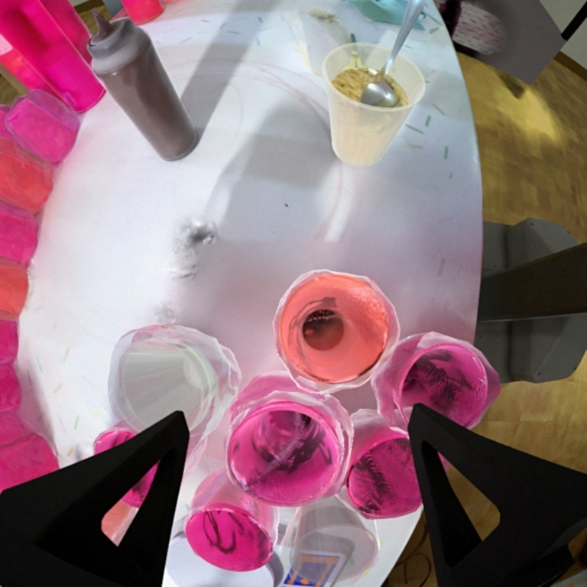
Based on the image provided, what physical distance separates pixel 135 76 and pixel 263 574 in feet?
1.784

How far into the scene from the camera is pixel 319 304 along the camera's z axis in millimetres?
287

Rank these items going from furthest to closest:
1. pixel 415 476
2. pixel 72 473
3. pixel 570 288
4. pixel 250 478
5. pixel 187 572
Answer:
pixel 570 288, pixel 187 572, pixel 415 476, pixel 250 478, pixel 72 473

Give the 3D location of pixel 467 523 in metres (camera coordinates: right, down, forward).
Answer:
(0.058, 0.076, 0.067)

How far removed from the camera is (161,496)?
80 millimetres

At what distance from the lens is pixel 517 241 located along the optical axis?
2.338 ft

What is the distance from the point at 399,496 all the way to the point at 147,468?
0.217 metres

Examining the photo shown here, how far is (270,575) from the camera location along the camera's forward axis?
0.797 ft

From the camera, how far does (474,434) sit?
0.069 metres

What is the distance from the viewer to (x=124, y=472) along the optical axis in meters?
0.060

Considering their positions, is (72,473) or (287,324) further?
(287,324)

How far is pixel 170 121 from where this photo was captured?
0.920 ft

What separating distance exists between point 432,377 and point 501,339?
67.8 cm

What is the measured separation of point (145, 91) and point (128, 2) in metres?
0.438

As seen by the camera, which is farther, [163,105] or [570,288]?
[570,288]

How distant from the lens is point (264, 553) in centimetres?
18.7

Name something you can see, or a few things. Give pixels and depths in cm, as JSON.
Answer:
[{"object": "pink drizzled cup", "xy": [303, 468], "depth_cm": 21.3}, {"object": "brown squeeze bottle", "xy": [160, 113], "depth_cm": 26.2}, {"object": "orange cup", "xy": [348, 335], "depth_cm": 28.8}]

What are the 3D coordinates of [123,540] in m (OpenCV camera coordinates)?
(-0.057, 0.083, 0.065)
